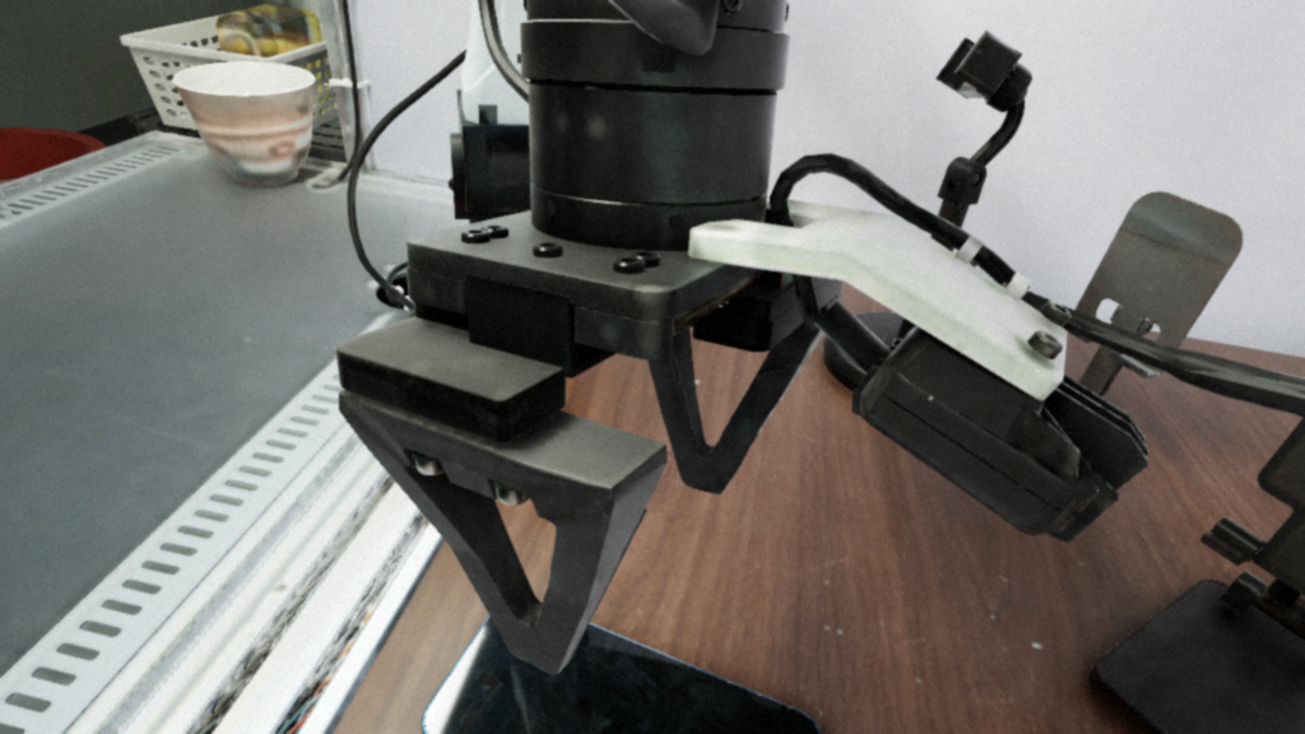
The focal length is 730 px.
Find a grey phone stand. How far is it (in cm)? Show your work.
Location: (1169, 245)
Edges: (1111, 240), (1211, 295)
Apparent size = √((1211 - 1111)² + (295 - 240)²) = 114 px
Physical size ≈ 6.7 cm
Distance = focal length · physical size / apparent size = 730 · 6.7 / 114 = 42.9 cm
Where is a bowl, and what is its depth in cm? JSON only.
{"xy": [274, 108], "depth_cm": 64.2}
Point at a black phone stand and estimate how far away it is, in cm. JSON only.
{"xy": [1008, 86], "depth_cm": 41.9}
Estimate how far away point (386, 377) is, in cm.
13.8
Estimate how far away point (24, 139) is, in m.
1.02
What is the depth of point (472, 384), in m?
0.13
